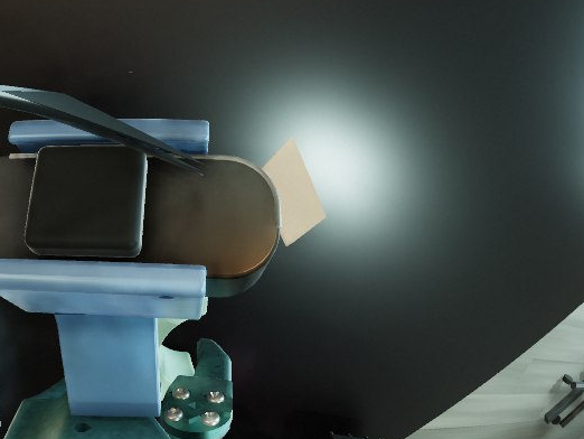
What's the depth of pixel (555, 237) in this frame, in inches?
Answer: 11.8 inches
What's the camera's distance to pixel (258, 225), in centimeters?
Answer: 9.5 centimeters
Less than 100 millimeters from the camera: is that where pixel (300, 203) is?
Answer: nope
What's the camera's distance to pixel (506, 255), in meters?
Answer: 0.283 meters
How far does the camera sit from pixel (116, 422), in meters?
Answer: 0.107 meters
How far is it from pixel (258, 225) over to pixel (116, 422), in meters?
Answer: 0.063 meters
